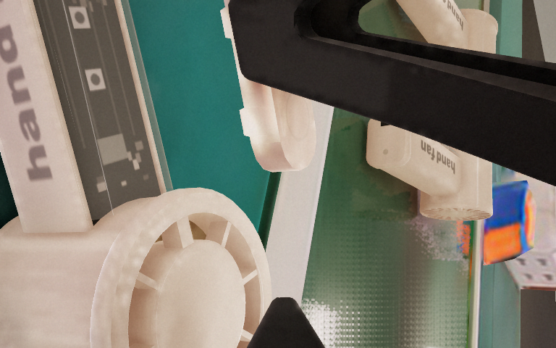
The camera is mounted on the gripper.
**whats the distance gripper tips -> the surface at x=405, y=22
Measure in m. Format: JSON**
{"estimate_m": 0.386}

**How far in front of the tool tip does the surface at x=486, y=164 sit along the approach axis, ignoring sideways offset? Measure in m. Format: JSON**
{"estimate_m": 0.294}

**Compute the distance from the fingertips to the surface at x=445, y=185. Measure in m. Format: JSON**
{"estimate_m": 0.306}

